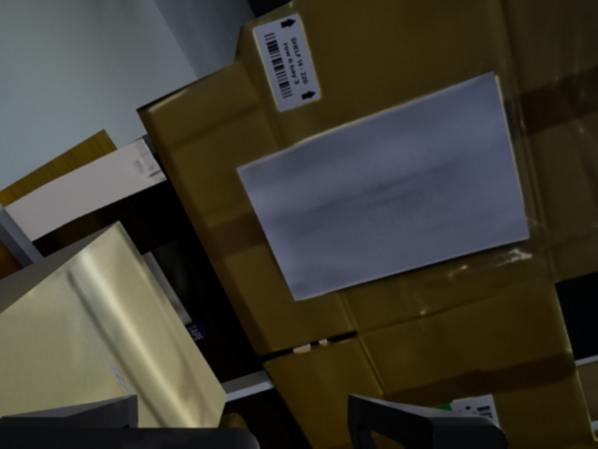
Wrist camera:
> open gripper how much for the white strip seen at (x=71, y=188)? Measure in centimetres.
About 6.2 centimetres
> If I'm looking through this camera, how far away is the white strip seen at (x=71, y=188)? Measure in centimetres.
About 62.4 centimetres
